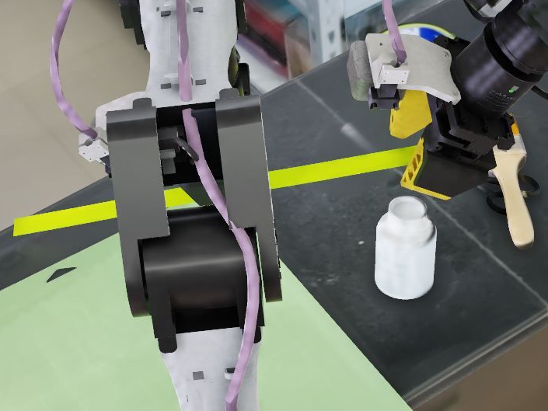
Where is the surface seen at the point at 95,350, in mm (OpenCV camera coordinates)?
(-154, 124, 1432)

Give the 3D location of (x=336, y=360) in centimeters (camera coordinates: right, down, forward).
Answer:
(5.3, 13.0, 140.3)

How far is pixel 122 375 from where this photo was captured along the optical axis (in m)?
1.41

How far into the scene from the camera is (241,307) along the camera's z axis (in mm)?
981

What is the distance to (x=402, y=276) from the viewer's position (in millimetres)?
1423

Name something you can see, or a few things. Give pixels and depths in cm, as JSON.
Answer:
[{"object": "yellow tape", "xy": [319, 174], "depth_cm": 136.6}, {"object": "scissors", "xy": [494, 207], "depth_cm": 150.5}, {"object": "white bottle", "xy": [399, 265], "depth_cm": 141.5}]

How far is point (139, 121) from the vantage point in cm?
96.3

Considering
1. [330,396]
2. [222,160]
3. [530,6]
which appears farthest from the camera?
[330,396]

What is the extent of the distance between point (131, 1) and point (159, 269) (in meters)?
0.26

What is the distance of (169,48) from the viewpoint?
1.04 meters

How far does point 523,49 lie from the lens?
1.22 metres

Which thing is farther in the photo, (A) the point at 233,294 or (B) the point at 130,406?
(B) the point at 130,406

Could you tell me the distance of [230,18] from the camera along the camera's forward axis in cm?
111.6

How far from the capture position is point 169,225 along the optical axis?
98.0 cm

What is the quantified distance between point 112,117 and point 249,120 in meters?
0.08

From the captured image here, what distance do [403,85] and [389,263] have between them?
0.747 feet

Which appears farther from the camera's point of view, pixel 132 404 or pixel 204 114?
pixel 132 404

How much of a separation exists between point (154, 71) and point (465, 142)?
0.33m
